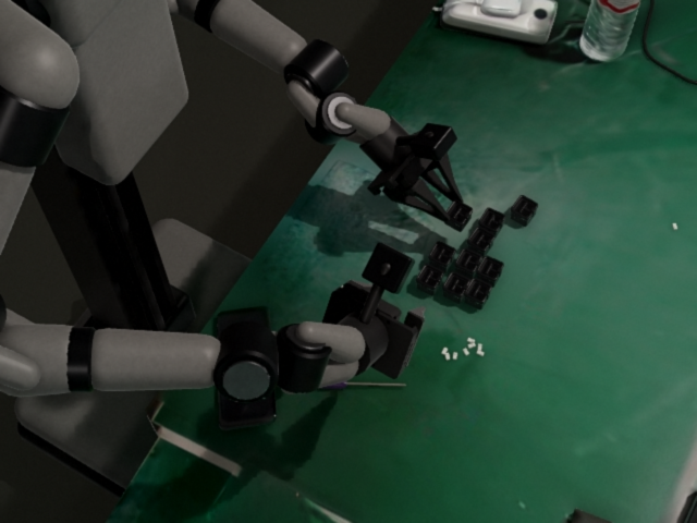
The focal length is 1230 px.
### Say which is more distant from the camera: pixel column 628, row 33 or pixel column 170, row 235.
A. pixel column 170, row 235
B. pixel column 628, row 33
A

### depth of the small black open box located at column 460, row 209
A. 1.58 m
B. 3.23 m
A

### Distance of the water bottle located at column 613, row 36 from the lens?
A. 0.81 m
B. 3.69 m
C. 1.73 m
C

### Please report the distance between the lens and pixel column 33, row 348.
A. 2.25 m
B. 1.18 m
B

